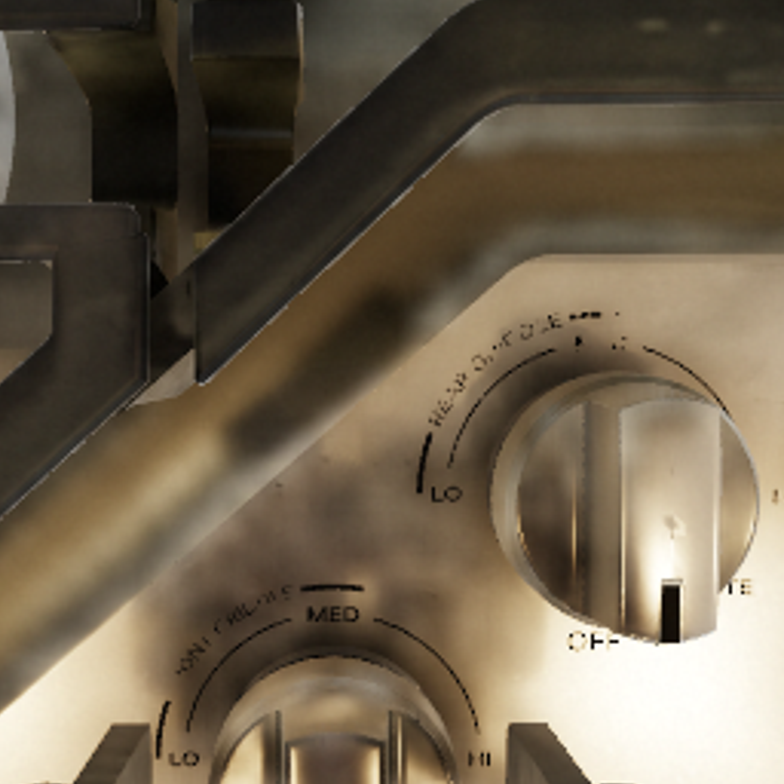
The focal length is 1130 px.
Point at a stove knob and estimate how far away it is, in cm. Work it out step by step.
Location: (681, 506)
Endpoints: (496, 458), (753, 543)
Apparent span = √((753 − 496)² + (543 − 458)²) = 271 px
Actual span ≈ 4.3 cm
Depth = focal length × actual span ÷ apparent span = 1130 × 4.3 ÷ 271 = 17.9 cm
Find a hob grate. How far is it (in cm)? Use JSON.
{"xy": [506, 62], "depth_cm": 16.9}
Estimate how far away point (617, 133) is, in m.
0.237
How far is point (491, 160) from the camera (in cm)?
23.1
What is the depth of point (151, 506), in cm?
21.4
